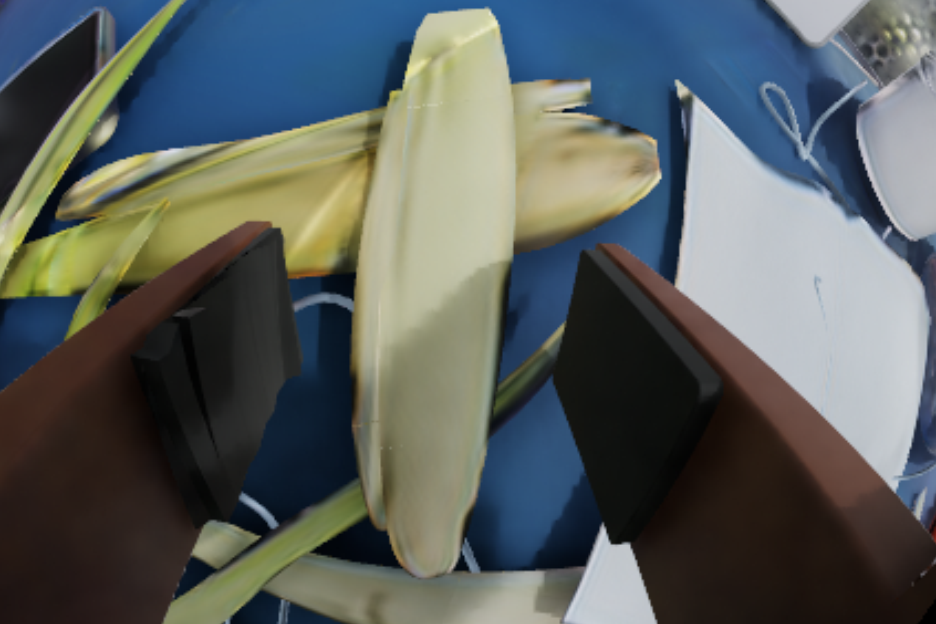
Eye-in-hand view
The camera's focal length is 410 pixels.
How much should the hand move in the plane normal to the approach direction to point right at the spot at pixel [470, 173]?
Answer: In the gripper frame, pointing the fingers straight at the spot at pixel [470, 173] calls for a shift of 0.8 cm to the right and 1.7 cm up.
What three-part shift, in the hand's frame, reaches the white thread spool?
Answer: Travel 20.7 cm to the right, 2.4 cm up and 4.4 cm forward.
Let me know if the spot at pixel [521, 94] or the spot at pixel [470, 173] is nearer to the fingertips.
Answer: The spot at pixel [470, 173] is nearest.
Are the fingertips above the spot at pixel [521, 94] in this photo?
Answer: No.
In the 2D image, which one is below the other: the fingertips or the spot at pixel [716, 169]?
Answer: The fingertips appear below the spot at pixel [716, 169] in the 2D image.
